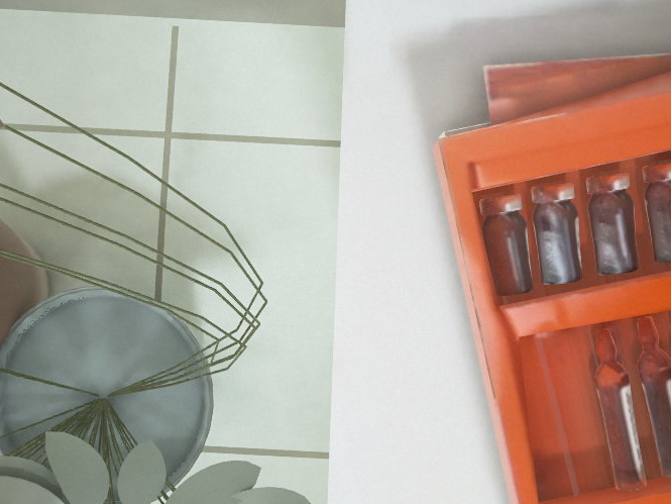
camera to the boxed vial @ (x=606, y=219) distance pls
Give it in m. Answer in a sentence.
Judging by eye, the boxed vial @ (x=606, y=219) is 0.56 metres from the camera.

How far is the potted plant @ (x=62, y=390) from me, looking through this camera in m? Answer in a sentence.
The camera sees the potted plant @ (x=62, y=390) at a depth of 1.24 metres.

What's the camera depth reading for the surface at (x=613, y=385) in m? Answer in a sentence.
Along the camera's viewing axis, the surface at (x=613, y=385) is 0.56 metres out.

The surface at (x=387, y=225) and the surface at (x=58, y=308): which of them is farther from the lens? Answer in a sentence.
In terms of distance to the camera, between the surface at (x=387, y=225) and the surface at (x=58, y=308) the larger belongs to the surface at (x=58, y=308).

